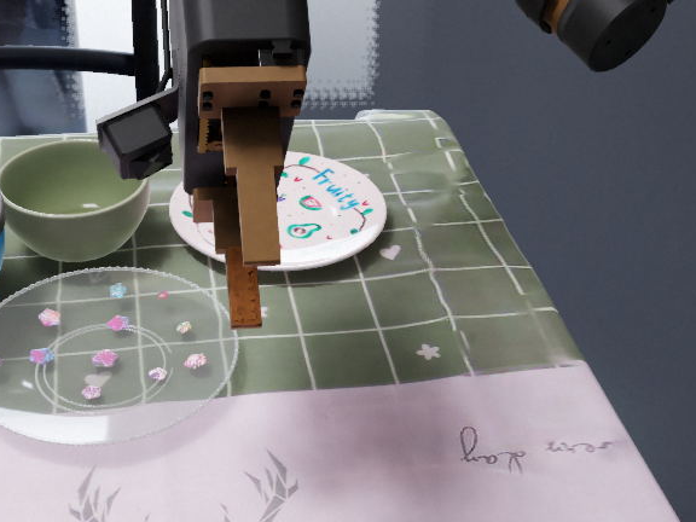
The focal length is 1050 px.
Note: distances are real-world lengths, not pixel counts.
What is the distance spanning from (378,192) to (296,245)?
77 mm

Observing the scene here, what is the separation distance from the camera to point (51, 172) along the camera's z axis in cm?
67.5

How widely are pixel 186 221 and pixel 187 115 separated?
262mm

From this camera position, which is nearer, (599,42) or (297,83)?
(297,83)

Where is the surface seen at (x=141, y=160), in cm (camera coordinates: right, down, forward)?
(-8.2, -4.0, 41.4)

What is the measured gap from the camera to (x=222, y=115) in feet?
1.25

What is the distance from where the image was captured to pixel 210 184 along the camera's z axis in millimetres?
481

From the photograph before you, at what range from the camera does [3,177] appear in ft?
2.09

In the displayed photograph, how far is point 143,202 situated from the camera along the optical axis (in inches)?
24.93

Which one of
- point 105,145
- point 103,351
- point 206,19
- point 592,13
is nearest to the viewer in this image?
point 206,19

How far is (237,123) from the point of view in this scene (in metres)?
0.38

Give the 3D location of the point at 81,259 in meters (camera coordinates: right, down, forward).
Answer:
(-0.162, -0.001, 0.631)

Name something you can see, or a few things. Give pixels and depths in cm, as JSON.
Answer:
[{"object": "chair", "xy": [75, 58], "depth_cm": 125.4}, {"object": "clear plate", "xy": [128, 332], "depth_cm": 58.9}]

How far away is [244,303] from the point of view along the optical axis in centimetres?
44.6

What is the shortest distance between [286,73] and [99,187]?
0.34 metres

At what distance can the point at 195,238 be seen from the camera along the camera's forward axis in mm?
655

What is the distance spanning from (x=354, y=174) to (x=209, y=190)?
272 mm

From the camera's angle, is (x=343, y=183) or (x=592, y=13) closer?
(x=592, y=13)
